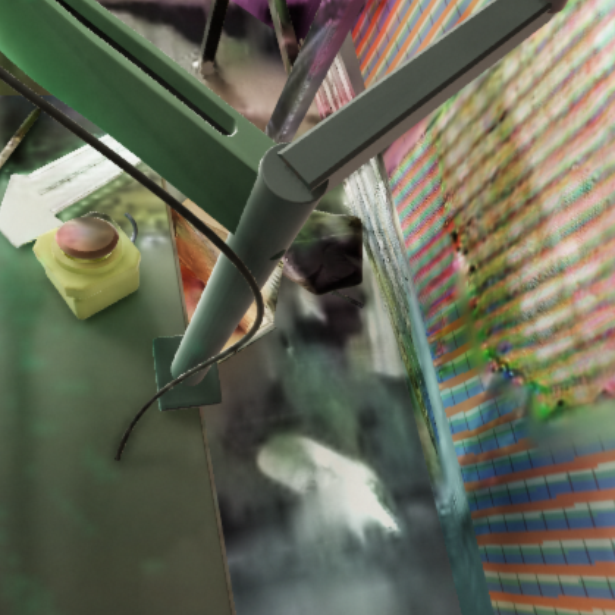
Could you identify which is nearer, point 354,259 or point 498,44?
point 498,44

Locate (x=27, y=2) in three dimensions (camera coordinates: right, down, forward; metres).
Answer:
(-0.112, -0.122, 0.253)

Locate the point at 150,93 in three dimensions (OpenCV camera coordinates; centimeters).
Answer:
(-6.2, -8.5, 25.1)

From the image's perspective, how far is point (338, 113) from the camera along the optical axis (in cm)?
25.8

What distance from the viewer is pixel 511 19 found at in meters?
0.293

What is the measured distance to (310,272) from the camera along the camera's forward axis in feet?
4.443

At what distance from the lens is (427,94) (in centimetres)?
27.1

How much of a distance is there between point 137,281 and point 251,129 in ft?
0.978

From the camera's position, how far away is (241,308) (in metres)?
0.357

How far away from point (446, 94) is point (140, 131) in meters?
0.137

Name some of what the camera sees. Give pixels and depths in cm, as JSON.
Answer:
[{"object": "emergency stop button", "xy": [87, 273], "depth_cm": 47.1}]

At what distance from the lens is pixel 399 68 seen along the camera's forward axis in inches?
10.71

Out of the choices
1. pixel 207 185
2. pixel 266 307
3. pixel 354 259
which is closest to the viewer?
pixel 207 185

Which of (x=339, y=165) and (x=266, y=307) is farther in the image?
(x=266, y=307)

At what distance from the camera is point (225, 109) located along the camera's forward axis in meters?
0.256

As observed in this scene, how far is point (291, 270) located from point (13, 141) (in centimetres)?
83.9

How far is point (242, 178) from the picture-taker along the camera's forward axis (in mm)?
257

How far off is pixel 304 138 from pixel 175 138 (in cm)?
5.5
